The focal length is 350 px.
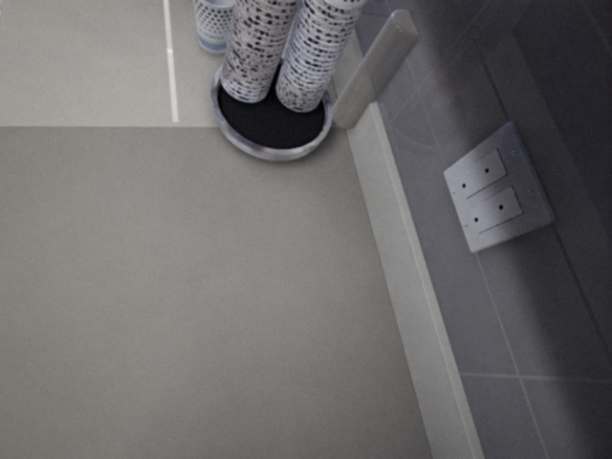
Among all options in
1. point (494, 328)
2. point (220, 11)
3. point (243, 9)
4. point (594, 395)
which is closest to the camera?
point (594, 395)

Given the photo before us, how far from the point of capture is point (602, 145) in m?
0.30

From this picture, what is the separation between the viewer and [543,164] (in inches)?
13.75

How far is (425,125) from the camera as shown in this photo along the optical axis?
0.51 m

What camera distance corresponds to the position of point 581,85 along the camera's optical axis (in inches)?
12.21

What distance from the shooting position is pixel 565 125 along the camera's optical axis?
326 millimetres

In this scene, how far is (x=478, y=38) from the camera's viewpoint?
408 millimetres

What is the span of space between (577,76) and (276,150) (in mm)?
417

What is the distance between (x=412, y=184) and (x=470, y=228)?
0.14m

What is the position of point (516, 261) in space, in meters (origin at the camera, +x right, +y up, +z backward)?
(0.233, -0.035, -0.387)

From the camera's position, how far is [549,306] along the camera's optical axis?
0.36 metres

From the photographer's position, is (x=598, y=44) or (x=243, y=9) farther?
(x=243, y=9)

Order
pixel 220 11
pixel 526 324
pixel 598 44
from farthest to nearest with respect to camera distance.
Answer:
pixel 220 11, pixel 526 324, pixel 598 44

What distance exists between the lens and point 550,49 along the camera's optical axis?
1.092ft

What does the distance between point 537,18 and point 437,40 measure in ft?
0.48

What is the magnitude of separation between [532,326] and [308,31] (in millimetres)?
482

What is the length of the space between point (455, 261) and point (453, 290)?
0.04m

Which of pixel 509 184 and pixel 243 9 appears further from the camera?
pixel 243 9

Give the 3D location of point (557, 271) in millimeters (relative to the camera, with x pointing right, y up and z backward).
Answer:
(248, -41, -346)

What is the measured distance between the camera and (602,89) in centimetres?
29.5

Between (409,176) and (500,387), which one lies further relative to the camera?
(409,176)

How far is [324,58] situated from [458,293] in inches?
15.81

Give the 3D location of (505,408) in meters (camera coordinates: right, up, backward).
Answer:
(0.239, -0.215, -0.420)
